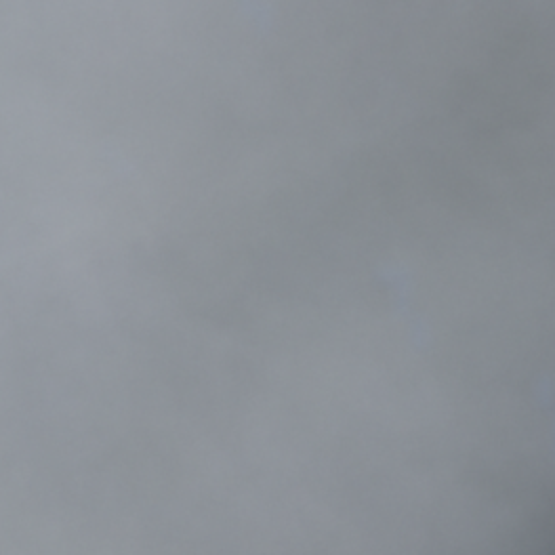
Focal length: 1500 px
What distance separates the spot at x=488, y=425 from the camera, in millimetres? Just the number.
1055
Please estimate how far the spot at x=522, y=385 lies from the spot at x=490, y=471. (Unit: millimetres) Just the number.
66
What distance separates the spot at x=305, y=364 from the camera, in millimetres? Just the number.
964
Looking at this photo, what's the depth of the spot at x=490, y=471, in millimetres? Just the number.
1069
How far into the scene is the spot at x=522, y=385, counting from the camera, in millimetres? Just the number.
1058
